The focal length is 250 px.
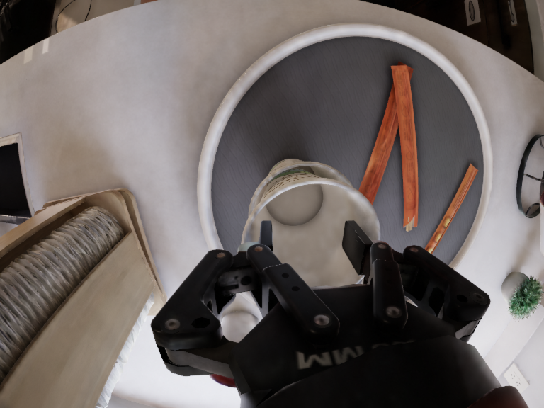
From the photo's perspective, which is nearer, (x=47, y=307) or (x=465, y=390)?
(x=465, y=390)

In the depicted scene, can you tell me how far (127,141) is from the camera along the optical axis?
29.3 cm

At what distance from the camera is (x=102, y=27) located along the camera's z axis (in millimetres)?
232

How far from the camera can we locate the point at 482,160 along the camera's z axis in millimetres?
289

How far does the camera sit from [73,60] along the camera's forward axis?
244 mm

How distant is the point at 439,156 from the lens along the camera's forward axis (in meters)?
0.29

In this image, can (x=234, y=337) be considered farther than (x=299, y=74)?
Yes

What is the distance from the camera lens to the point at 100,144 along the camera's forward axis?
292 mm

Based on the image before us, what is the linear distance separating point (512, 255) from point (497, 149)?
0.982ft

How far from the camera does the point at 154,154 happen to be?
0.30 metres

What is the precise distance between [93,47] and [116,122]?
0.13 meters

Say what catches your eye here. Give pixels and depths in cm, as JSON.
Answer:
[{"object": "orange packet", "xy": [435, 236], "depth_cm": 32.5}, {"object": "small green plant", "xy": [523, 305], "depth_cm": 33.6}, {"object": "black wire rack", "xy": [523, 162], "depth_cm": 30.6}, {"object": "chopstick pack", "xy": [409, 157], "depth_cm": 27.9}]

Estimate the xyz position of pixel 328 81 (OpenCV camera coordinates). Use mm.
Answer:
(64, -140, 256)

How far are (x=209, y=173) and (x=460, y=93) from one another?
36.2 centimetres

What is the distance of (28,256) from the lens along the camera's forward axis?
0.15 metres

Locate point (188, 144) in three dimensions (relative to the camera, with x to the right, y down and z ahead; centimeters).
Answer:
(-10.6, -7.7, 29.9)

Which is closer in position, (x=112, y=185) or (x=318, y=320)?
(x=318, y=320)

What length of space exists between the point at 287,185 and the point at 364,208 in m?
0.05
